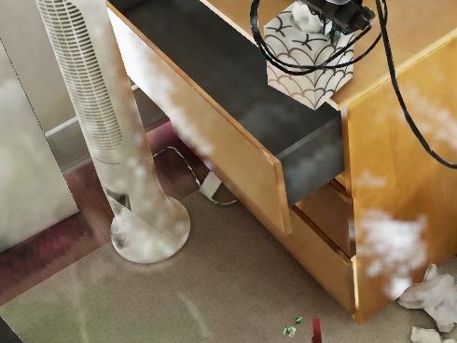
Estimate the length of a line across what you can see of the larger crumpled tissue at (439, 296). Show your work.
Actual size ≈ 11.1 cm
Edge pixels: (429, 314), (453, 276)
Apparent size = √((453 − 429)² + (314 − 276)²) = 45 px
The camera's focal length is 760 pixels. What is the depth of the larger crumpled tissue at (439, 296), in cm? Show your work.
Depth = focal length × actual size / apparent size = 760 × 11.1 / 45 = 187.5 cm
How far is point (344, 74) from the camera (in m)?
1.329
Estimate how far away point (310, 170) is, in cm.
142.9
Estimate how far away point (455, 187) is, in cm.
176.0
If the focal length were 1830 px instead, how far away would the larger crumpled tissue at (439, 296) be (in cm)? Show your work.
Depth = focal length × actual size / apparent size = 1830 × 11.1 / 45 = 451.4 cm
